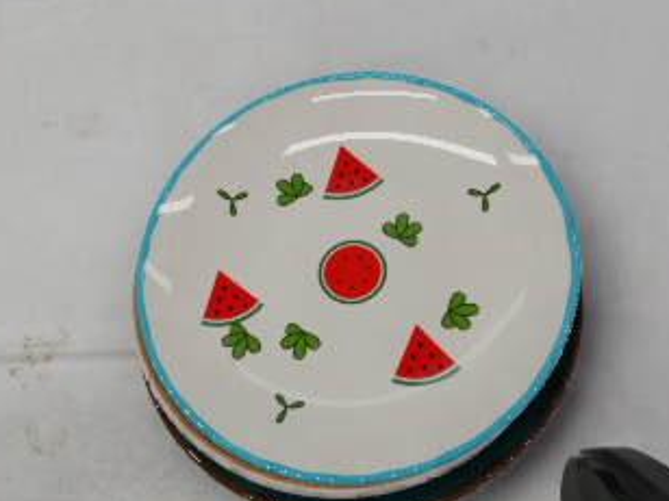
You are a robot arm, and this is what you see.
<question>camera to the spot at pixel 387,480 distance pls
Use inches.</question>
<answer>18.7in</answer>
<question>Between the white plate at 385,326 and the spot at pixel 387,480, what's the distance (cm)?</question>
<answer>7.5cm</answer>
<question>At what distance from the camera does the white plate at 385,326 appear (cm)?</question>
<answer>51.7cm</answer>
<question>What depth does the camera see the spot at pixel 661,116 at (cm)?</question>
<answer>59.4cm</answer>
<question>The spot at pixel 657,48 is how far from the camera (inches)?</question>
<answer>24.1in</answer>
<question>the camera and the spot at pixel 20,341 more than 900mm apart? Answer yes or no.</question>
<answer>No</answer>
